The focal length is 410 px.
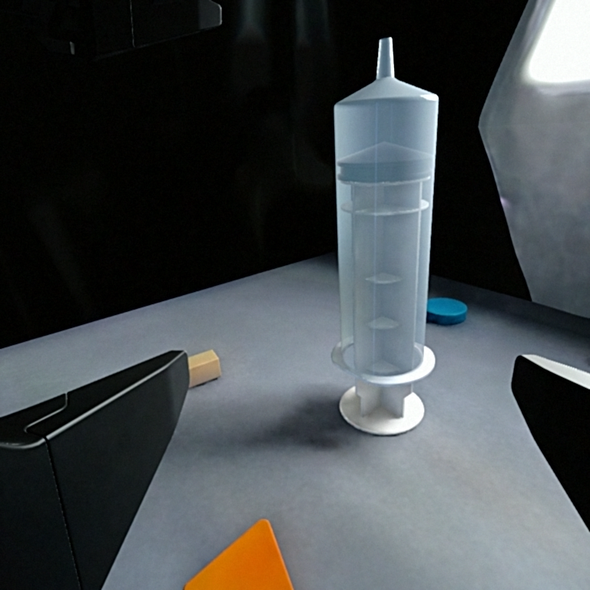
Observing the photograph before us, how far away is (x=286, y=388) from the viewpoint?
0.403m

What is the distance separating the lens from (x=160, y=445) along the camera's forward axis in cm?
9.4

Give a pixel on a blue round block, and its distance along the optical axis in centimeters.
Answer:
(451,307), 51.4 centimeters

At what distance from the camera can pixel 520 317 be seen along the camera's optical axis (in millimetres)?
507

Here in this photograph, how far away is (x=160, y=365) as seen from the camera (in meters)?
0.096

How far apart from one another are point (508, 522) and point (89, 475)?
0.892 feet

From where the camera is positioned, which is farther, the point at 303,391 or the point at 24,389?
the point at 24,389

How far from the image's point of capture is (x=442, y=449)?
315 millimetres

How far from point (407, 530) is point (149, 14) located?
33.5 centimetres

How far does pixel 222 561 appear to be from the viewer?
229 mm

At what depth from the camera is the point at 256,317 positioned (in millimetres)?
561

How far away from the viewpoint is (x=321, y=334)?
0.502m

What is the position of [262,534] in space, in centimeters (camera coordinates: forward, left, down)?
(24.3, 1.9, 14.1)

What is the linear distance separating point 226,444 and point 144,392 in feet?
0.885

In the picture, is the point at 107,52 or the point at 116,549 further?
the point at 107,52

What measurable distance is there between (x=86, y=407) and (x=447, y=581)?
237mm

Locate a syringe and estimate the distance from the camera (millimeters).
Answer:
[373, 304], 294 millimeters

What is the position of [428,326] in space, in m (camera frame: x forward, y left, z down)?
(0.503, -0.163, 0.038)
